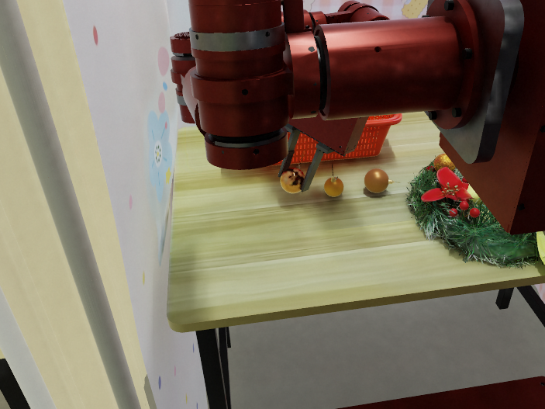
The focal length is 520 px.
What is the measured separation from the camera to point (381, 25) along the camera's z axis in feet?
1.377

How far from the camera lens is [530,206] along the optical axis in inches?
17.90

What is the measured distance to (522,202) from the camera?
450 millimetres

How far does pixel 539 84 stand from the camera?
0.396 m

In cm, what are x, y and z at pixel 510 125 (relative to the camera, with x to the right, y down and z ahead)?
(20.9, -6.9, 44.5)

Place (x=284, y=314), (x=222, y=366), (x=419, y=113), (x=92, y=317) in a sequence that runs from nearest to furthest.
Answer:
1. (x=92, y=317)
2. (x=284, y=314)
3. (x=419, y=113)
4. (x=222, y=366)

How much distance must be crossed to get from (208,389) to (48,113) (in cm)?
60.1

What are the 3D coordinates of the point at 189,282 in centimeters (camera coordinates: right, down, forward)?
(-12.9, 12.0, 82.7)

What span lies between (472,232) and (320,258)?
0.821 ft

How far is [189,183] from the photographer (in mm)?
1046

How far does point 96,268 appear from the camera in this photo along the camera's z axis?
59.4cm

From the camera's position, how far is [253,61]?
39.9 centimetres

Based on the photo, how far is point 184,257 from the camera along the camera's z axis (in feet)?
2.864

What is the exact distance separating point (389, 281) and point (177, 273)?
33.5 centimetres

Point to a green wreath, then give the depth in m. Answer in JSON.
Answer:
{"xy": [450, 191], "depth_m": 0.867}

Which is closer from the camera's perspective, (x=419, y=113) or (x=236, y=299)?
(x=236, y=299)

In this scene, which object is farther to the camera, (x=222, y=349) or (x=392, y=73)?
(x=222, y=349)

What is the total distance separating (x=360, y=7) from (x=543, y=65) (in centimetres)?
42.8

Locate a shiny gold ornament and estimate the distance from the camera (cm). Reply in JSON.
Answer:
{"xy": [288, 181], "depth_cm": 93.9}
